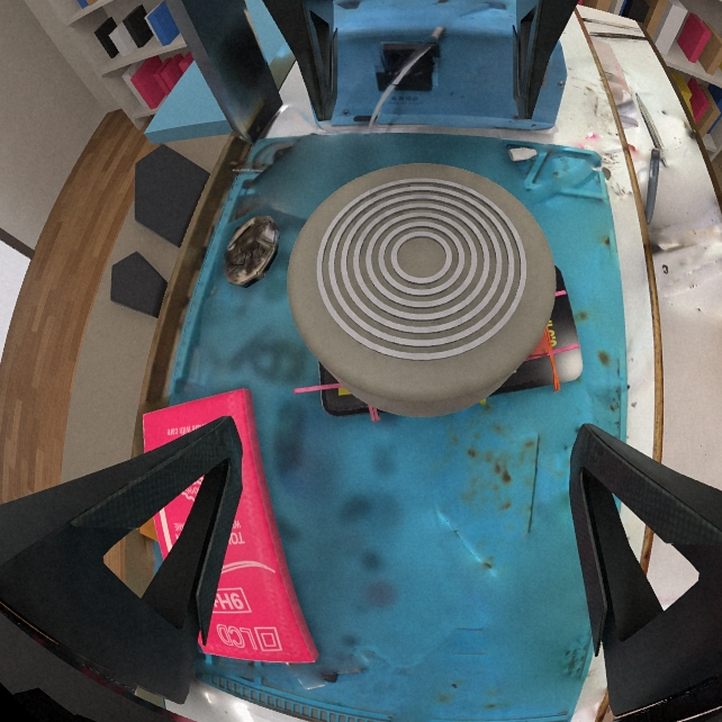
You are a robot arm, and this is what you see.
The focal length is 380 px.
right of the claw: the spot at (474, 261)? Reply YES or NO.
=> YES.
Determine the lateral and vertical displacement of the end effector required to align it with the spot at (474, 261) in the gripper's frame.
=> Shift 2.9 centimeters right and 2.5 centimeters up.
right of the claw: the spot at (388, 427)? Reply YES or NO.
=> NO.
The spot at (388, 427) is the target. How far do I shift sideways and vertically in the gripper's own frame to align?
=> You'd move 1.2 centimeters left and 7.8 centimeters down.
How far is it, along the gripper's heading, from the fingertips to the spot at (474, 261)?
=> Estimated 8.4 centimeters.
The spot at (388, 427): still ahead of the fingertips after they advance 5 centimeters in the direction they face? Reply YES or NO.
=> YES.
